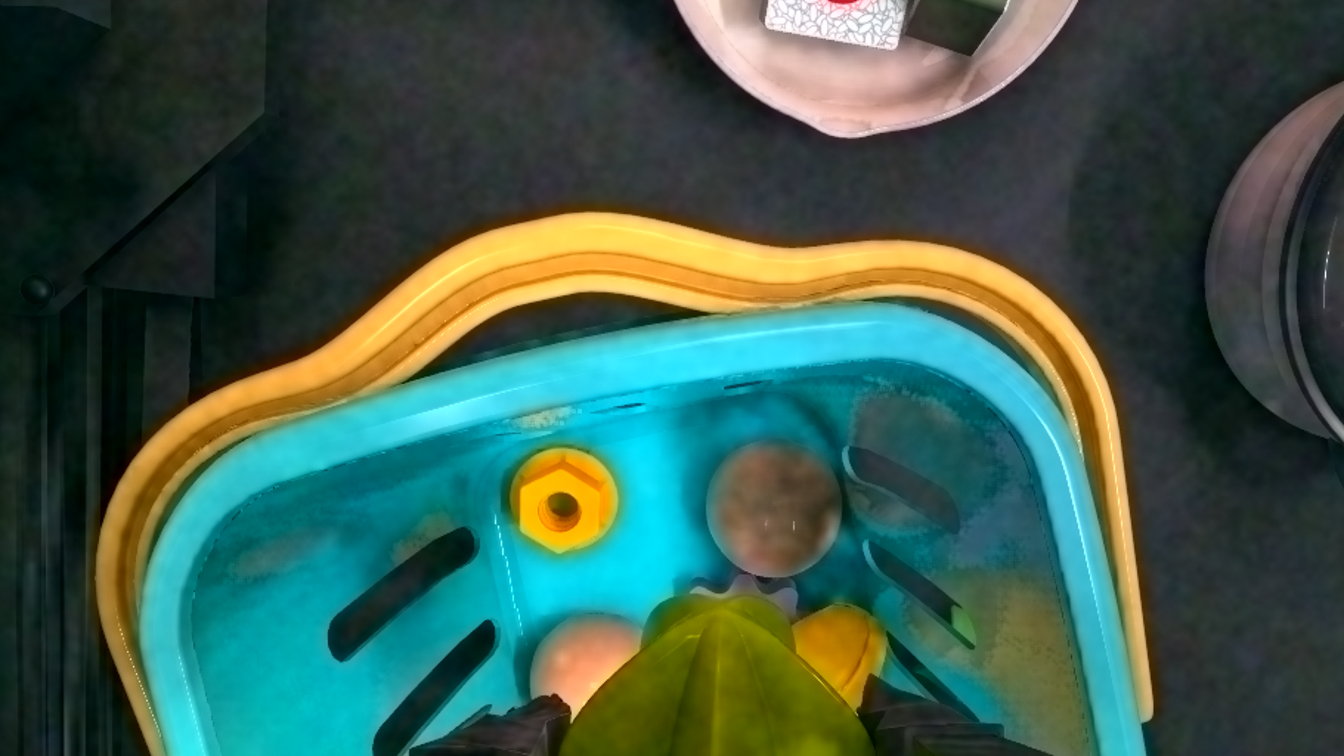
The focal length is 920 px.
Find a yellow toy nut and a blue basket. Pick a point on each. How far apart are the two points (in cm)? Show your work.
Yellow toy nut: at (544, 530), depth ≈ 28.4 cm
Blue basket: at (359, 424), depth ≈ 16.1 cm
Gap in the image plane ≈ 3.4 cm
Depth gap = 28.4 − 16.1 = 12.3 cm
Total distance = √(gap in the image plane² + depth gap²) = √(3.4² + 12.3²) = 12.8 cm
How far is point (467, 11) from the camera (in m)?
0.27
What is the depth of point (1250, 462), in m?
0.30
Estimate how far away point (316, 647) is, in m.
0.21
